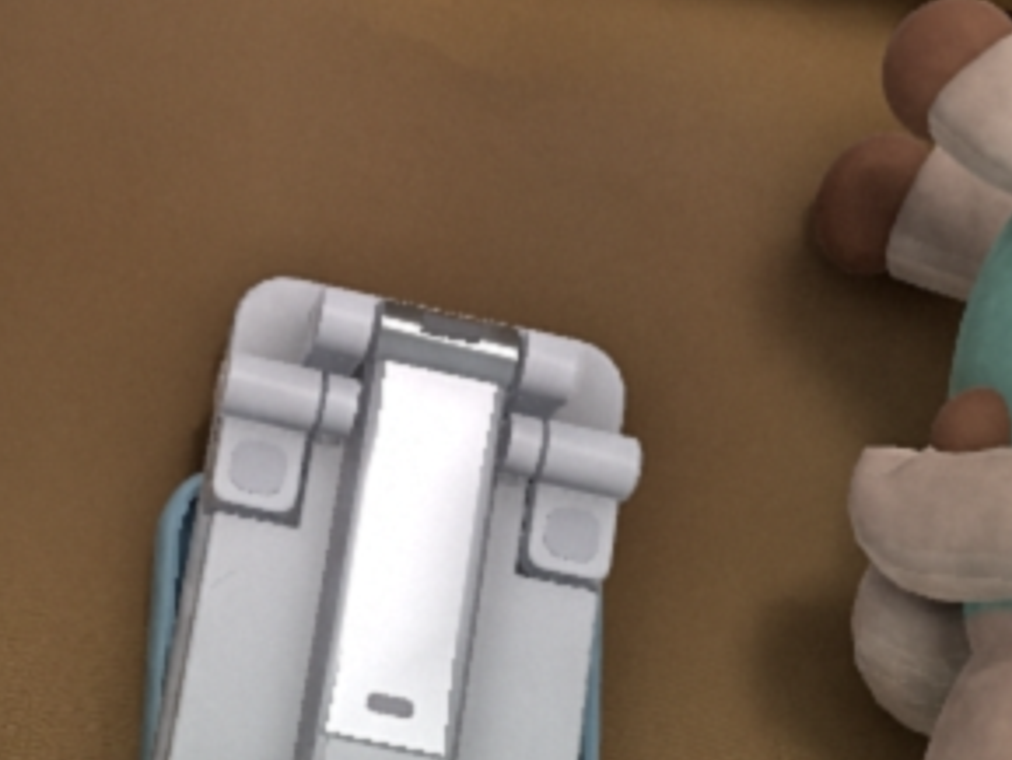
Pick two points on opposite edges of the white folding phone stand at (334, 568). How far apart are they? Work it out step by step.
Physical size ≈ 6.6 cm
Edges: (189, 543), (598, 614)
Size in pixels = √((598 - 189)² + (614 - 543)²) = 415 px
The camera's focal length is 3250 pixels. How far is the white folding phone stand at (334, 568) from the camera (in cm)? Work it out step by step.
Distance from the camera = focal length · physical size / size in pixels = 3250 · 6.6 / 415 = 51.7 cm
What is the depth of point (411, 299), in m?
0.558
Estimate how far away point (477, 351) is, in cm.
52.3
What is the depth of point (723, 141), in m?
0.580
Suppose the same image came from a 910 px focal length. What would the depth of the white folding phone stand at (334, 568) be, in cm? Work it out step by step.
Distance from the camera = focal length · physical size / size in pixels = 910 · 6.6 / 415 = 14.5 cm
